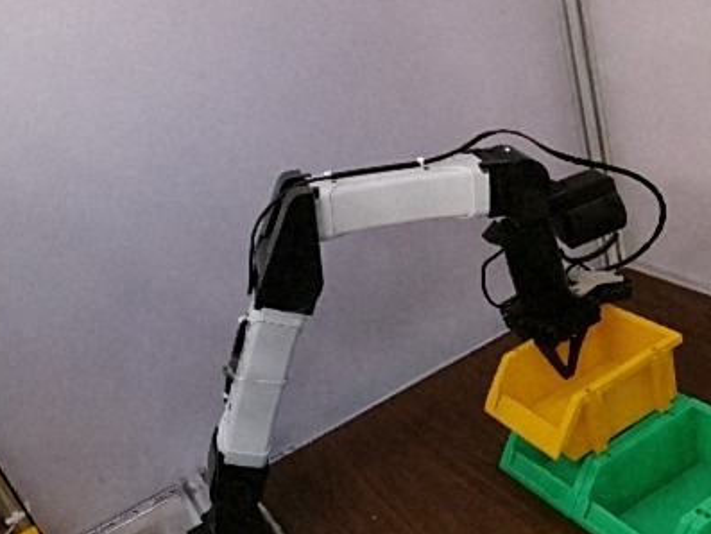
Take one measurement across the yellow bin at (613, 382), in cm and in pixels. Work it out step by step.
True size: about 19.4 cm
Edges: (512, 428), (673, 331)
Size in pixels = sqrt((673 - 512)^2 + (428 - 331)^2) = 188 px
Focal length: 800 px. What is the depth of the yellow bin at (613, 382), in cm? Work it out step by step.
Distance = focal length * true size / size in pixels = 800 * 19.4 / 188 = 82.6 cm
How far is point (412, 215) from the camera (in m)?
0.815
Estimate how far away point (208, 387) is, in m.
1.157
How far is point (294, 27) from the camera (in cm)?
105.0
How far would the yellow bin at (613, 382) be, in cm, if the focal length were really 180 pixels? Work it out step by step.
Distance = focal length * true size / size in pixels = 180 * 19.4 / 188 = 18.6 cm
